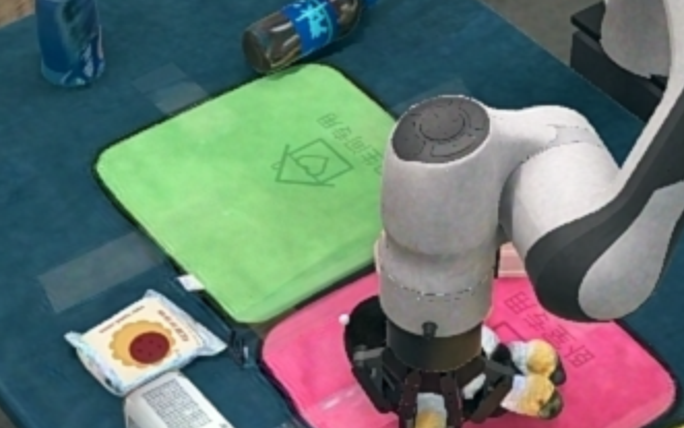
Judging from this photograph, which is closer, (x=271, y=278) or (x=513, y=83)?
(x=271, y=278)

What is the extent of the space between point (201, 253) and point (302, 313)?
0.125m

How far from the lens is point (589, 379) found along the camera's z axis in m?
1.674

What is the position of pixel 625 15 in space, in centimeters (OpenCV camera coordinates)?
(29.1, -20.4, 197.2)

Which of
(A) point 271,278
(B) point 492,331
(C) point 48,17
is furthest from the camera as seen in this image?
(C) point 48,17

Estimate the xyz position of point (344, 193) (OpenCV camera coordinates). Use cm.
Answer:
(0.2, -2.0, 185.1)

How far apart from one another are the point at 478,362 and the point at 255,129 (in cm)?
49.7

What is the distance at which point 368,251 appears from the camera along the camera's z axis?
1.791 m

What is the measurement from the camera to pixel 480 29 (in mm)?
2045

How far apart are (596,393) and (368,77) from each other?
481 millimetres

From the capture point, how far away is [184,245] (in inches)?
70.77

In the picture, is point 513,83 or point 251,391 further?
point 513,83

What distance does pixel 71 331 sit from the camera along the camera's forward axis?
1.699 metres

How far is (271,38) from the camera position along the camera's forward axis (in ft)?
6.410

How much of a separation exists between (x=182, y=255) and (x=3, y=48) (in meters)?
0.385

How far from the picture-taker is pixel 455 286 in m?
1.417

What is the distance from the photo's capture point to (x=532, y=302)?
1743mm
